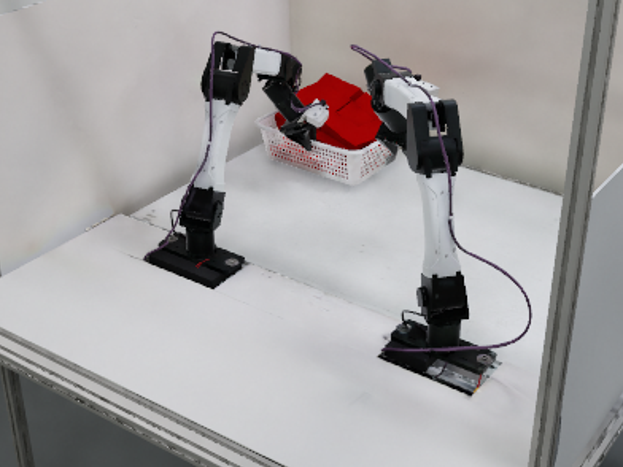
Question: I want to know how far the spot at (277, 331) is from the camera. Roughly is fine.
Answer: I'd estimate 206cm.

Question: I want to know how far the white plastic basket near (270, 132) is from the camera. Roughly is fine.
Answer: I'd estimate 266cm.

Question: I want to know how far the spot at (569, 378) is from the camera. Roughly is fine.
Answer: I'd estimate 155cm.

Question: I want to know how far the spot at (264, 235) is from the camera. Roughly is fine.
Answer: I'd estimate 239cm.

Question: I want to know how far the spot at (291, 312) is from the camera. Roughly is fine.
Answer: I'd estimate 212cm.

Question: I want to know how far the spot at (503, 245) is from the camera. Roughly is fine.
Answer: I'd estimate 235cm.

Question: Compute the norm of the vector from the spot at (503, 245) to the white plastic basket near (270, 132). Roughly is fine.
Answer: That's roughly 68cm.

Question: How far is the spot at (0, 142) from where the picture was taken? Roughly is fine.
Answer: Close to 216cm.

